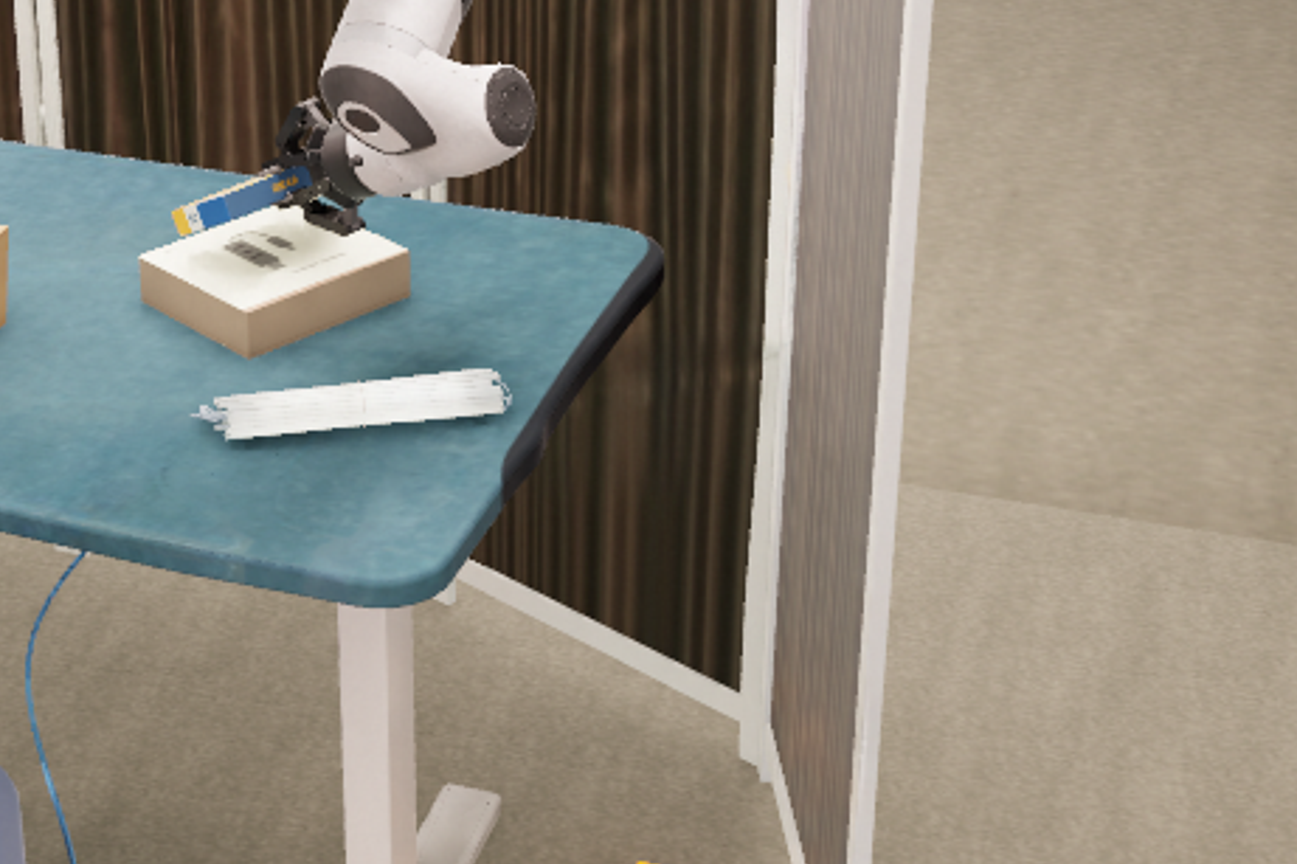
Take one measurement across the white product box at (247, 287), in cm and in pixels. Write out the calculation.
True size ≈ 22.1 cm
Edges: (169, 316), (382, 238)
Size in the image = √((382 - 169)² + (316 - 238)²) = 227 px
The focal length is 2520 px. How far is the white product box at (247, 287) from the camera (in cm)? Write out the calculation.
Distance from the camera = focal length · true size / size in the image = 2520 · 22.1 / 227 = 245.3 cm
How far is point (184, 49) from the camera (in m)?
3.080
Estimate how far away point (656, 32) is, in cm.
271.6
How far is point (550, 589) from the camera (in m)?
3.133
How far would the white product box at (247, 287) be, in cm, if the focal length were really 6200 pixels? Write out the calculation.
Distance from the camera = focal length · true size / size in the image = 6200 · 22.1 / 227 = 603.6 cm
